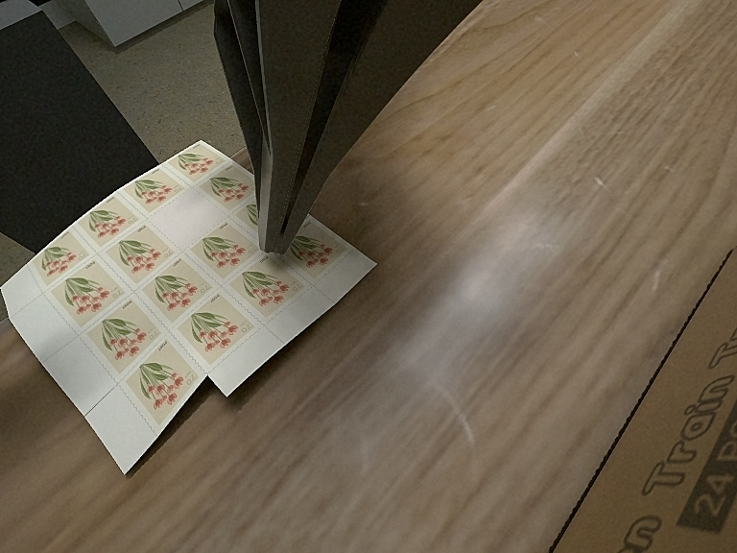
- So how far is point [3, 223] from point [528, 134]?
Options: 0.686 meters | 0.408 meters
- 0.408 meters
- Range to point [180, 334]?
Options: 0.230 meters | 0.122 meters | 0.034 meters | 0.065 meters
- 0.122 meters
- Checking: how far is point [282, 13] from point [180, 334]?
Options: 0.099 meters | 0.045 meters | 0.020 meters
- 0.099 meters
- What's the camera-distance offset of point [3, 223] beyond point [282, 13]?
Options: 2.450 meters | 0.235 meters | 1.121 meters | 0.513 meters
- 0.235 meters
- Compare the depth of point [489, 490] and point [528, 134]. Which is farther?
Options: point [489, 490] | point [528, 134]
- point [528, 134]
- Camera-to-point [181, 496] range?
Options: 0.188 meters | 0.033 meters | 0.059 meters | 0.105 meters
- 0.105 meters
